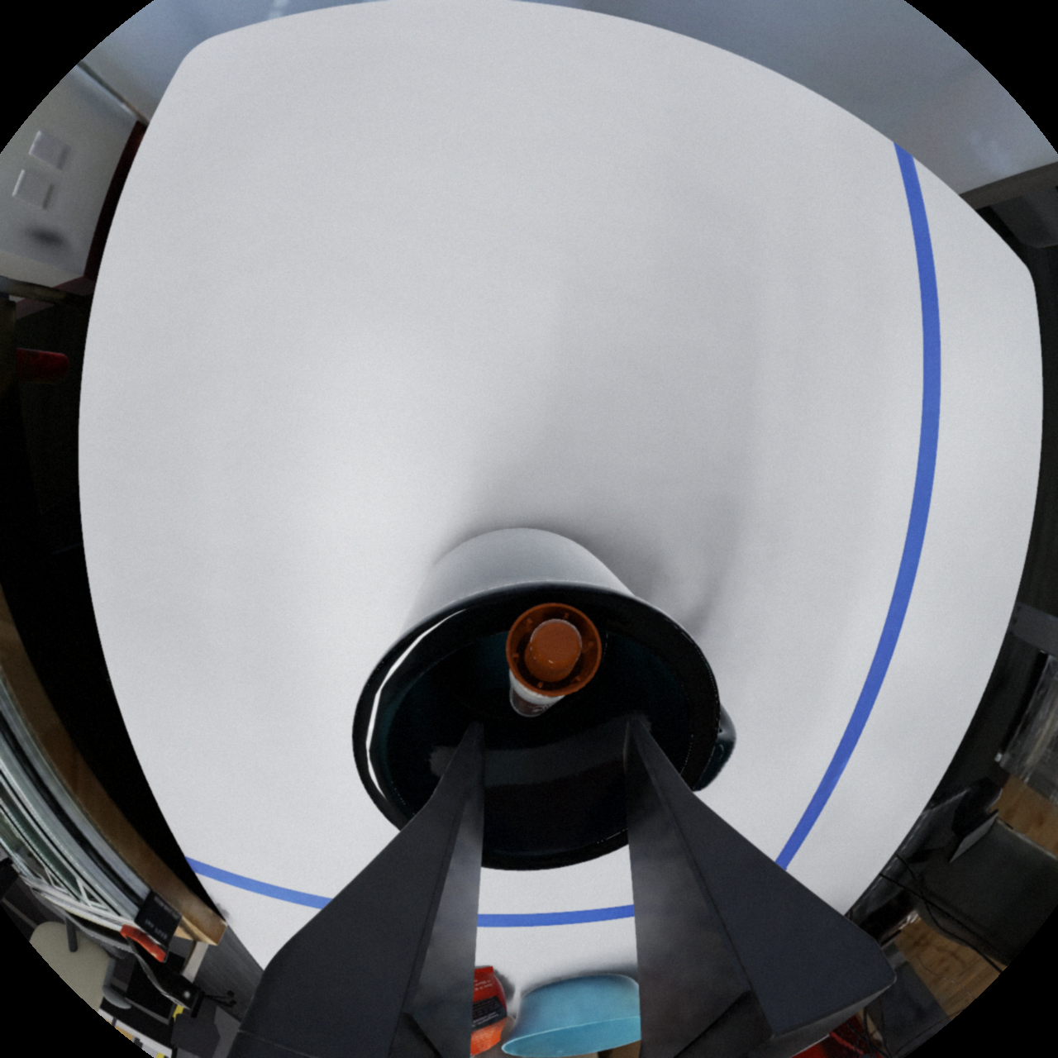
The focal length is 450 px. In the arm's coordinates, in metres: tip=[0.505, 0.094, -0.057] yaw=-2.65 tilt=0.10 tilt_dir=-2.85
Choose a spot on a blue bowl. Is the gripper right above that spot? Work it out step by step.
Blue bowl: pixel (605, 1002)
Spot straight below the gripper: (546, 705)
Offset right in the picture: about 0.072 m
Offset up in the picture: about -0.415 m
Picture right, in the arm's axes = (cos(yaw), sin(yaw)) = (cos(-2.65), sin(-2.65)) = (-0.882, -0.472)
Picture up, in the arm's axes = (-sin(yaw), cos(yaw)) = (0.472, -0.882)
Move = offset right * picture right + offset up * picture up = 0.072 * (-0.882, -0.472) + (-0.415) * (0.472, -0.882) = (-0.259, 0.332) m
New position = tip + move = (0.505, 0.094) + (-0.259, 0.332) = (0.246, 0.426) m
Distance to move = sqrt((-0.259)^2 + 0.332^2) = 0.421 m
Lined up (within 0.02 m)? 0.421 >= 0.02, so no
